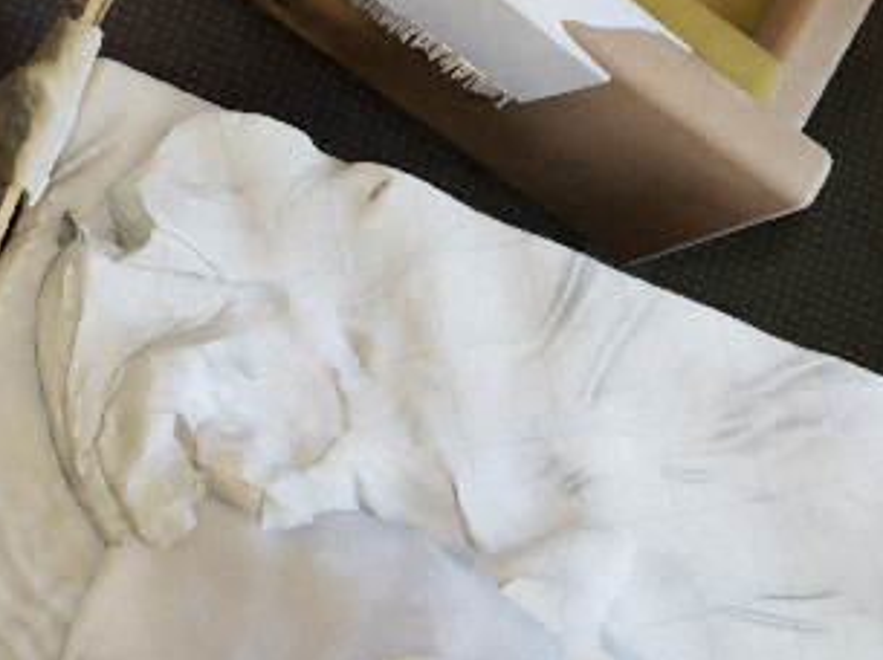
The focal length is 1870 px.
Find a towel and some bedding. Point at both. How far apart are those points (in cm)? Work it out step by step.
Towel: at (24, 102), depth ~ 269.8 cm
Bedding: at (227, 629), depth ~ 270.9 cm
Offset across the image ~ 81.8 cm
Depth offset = 270.9 - 269.8 = 1.1 cm
Straight-line distance = sqrt(offset across the image**2 + depth offset**2) = sqrt(81.8**2 + 1.1**2) = 81.8 cm
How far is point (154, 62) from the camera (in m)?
3.745
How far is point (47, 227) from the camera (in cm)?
297.3
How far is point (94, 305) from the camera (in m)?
2.884
